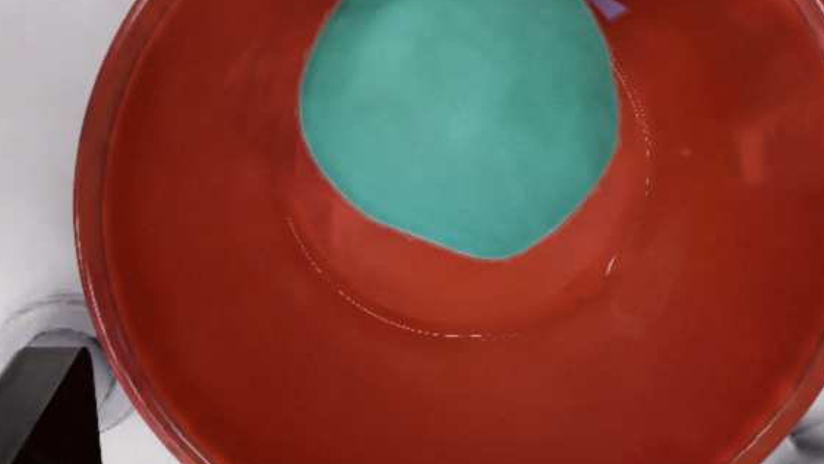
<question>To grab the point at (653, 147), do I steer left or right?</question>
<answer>right</answer>
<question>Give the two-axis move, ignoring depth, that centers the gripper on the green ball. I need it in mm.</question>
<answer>left 4 / up 24</answer>
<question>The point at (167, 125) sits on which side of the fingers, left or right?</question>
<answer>left</answer>
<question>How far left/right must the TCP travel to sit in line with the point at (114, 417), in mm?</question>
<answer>left 89</answer>
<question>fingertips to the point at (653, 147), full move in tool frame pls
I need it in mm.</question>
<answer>right 51 / down 11 / forward 134</answer>
